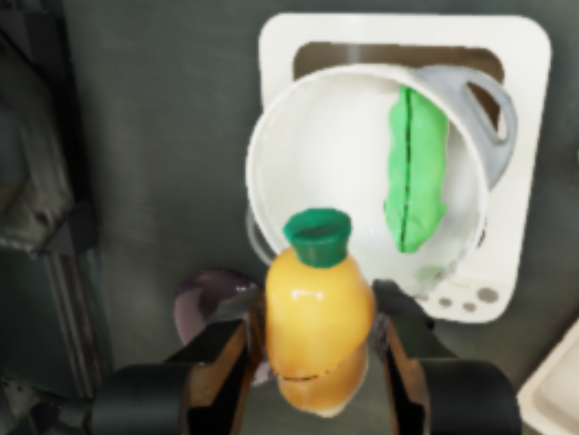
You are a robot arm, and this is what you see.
How far is it from pixel 286,139 over to the yellow-orange toy @ 319,293?
Answer:
13.7 centimetres.
Quick check: how far is pixel 393,291 from pixel 165,216?
Answer:
28.4 centimetres.
camera-to-pixel 165,216 minus camera-to-pixel 393,291?
Answer:
25.0 centimetres.
what depth is the yellow-orange toy @ 319,293 at
Answer:
14.9 centimetres.
Need the farther of pixel 391,18 and pixel 31,337 from the camera.
Answer:
Pixel 31,337.
